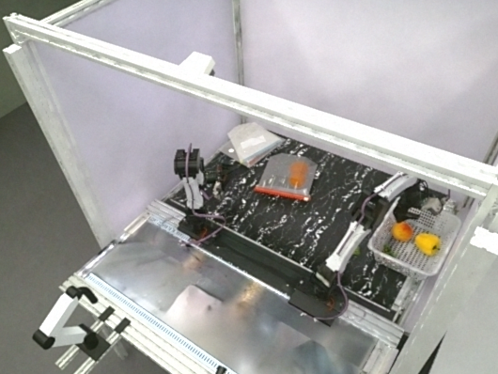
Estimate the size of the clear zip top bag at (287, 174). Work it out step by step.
Real size: about 24.4 cm
Edge pixels: (264, 170), (312, 180)
Size in the image = sqrt((312 - 264)^2 + (180 - 170)^2) = 49 px
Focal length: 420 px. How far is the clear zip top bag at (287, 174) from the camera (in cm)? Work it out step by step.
Depth = focal length * real size / size in the image = 420 * 24.4 / 49 = 209.1 cm
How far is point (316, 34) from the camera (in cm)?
183.7
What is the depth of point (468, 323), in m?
1.537
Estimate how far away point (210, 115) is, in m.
2.180
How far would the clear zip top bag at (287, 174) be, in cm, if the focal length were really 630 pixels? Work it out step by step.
Depth = focal length * real size / size in the image = 630 * 24.4 / 49 = 313.7 cm
